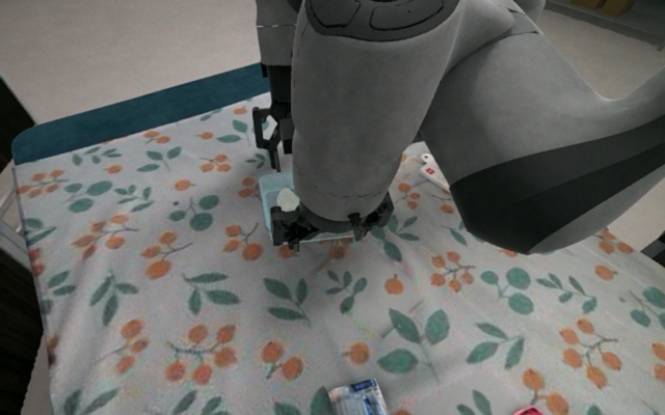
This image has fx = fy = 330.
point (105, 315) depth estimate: 0.398 metres
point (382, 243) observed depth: 0.485 metres
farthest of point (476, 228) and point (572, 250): point (572, 250)
